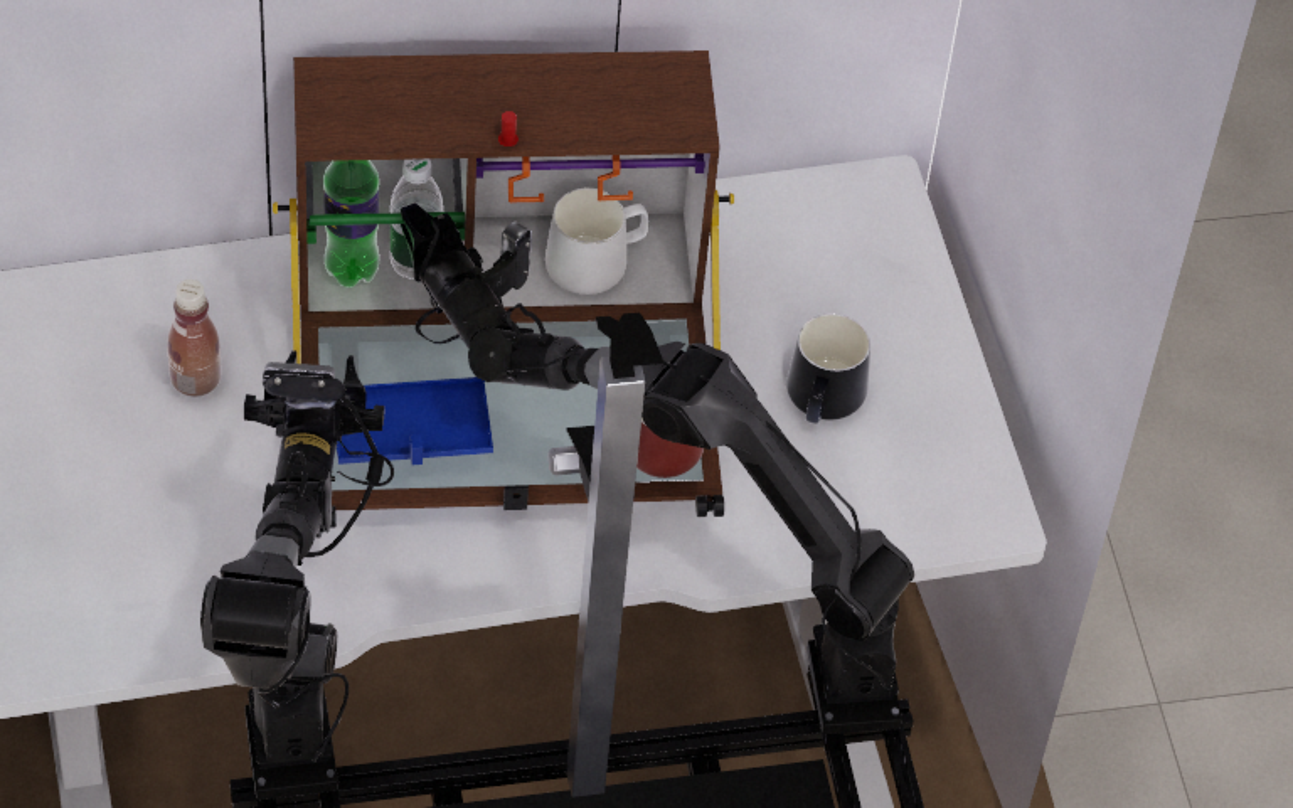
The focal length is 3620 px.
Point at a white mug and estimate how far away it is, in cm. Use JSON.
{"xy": [586, 224], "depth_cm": 419.8}
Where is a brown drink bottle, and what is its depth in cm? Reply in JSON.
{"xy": [187, 345], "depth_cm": 404.2}
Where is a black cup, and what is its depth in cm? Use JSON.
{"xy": [837, 352], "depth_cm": 418.8}
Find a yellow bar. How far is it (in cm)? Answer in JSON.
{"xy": [297, 297], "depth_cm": 401.6}
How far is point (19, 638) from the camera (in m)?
3.908
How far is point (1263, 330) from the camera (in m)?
5.172
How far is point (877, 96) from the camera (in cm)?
430.5
